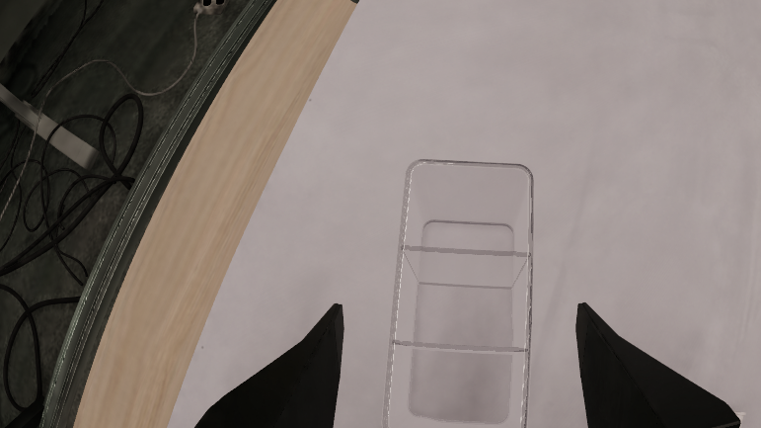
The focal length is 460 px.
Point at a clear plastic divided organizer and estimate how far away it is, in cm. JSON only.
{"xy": [437, 375], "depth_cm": 17.3}
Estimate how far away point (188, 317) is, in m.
0.295
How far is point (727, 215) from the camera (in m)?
0.298
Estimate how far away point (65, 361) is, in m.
0.765
